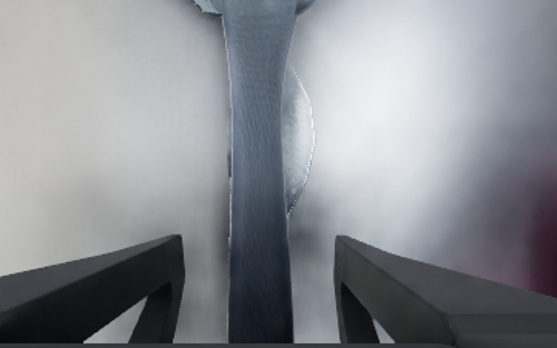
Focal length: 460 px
(1) How far is the spot at (261, 26) from where the picture was taken in inches? Format: JSON
Solution: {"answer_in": 5.3}
(2) How far away does the spot at (364, 17) sit from the point where this was shot in inches? Format: JSON
Solution: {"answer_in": 5.9}
(3) I'd like the distance from the camera to the spot at (13, 187). Report lengths in inches. Format: JSON
Solution: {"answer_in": 5.8}
(4) How far is it from the spot at (364, 17) over to the spot at (344, 39) in inches? Format: JSON
Solution: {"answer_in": 0.4}
(5) Find out if the spot at (179, 194) is farther than 4 in from the camera
Format: JSON
Solution: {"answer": true}
(6) Tell me the distance from the viewpoint to the spot at (344, 39). Report lengths in inches. Format: JSON
Solution: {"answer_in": 5.9}
(7) Estimate the distance between the camera and the spot at (300, 313). Report lengths in inches. Format: JSON
Solution: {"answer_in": 5.7}
